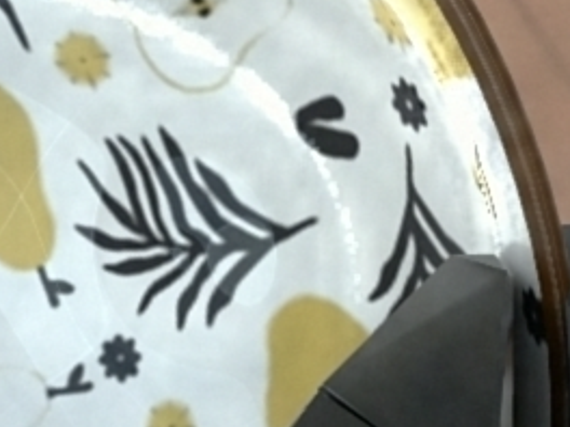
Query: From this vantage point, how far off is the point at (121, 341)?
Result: 0.165 m.
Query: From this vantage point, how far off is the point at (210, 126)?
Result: 0.154 m.
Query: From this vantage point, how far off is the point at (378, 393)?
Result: 0.076 m.
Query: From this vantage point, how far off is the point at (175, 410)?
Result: 0.162 m.
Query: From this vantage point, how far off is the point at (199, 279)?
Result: 0.158 m.
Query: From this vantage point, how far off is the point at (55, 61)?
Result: 0.159 m.
